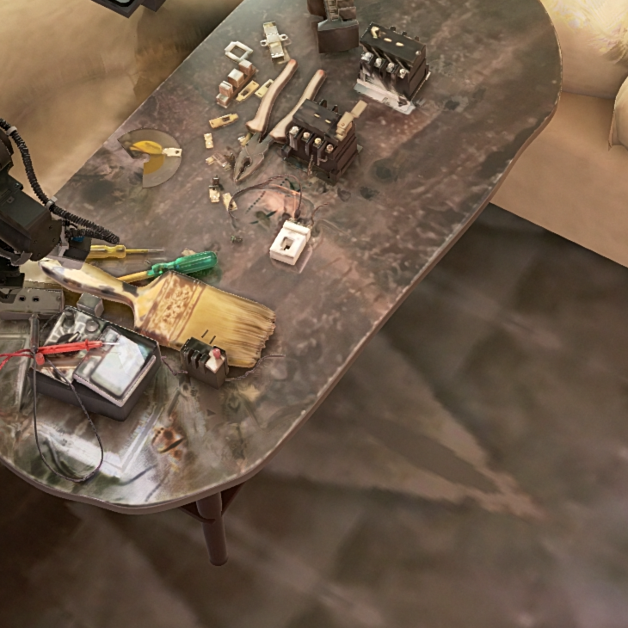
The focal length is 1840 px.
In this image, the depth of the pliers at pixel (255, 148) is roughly 2.50 m.
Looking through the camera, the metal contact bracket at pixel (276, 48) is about 2.59 m away.
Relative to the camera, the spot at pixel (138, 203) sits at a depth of 2.47 m.
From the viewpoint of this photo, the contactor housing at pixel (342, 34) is 2.56 m away.
